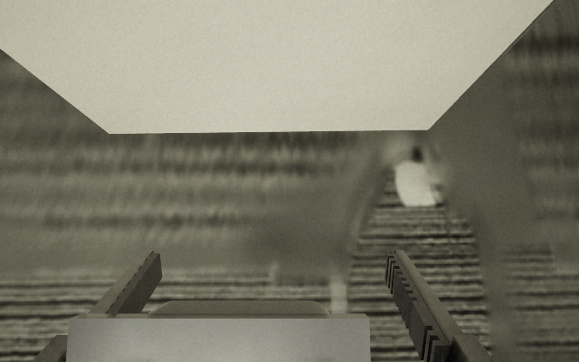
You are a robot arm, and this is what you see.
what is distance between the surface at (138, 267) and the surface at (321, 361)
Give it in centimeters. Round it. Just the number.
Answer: 12
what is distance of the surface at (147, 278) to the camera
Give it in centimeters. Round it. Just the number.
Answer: 14
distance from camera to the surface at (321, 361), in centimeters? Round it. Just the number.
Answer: 3
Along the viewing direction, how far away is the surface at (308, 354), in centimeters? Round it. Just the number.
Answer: 3
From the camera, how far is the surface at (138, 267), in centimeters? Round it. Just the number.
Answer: 14
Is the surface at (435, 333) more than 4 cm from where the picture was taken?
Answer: yes
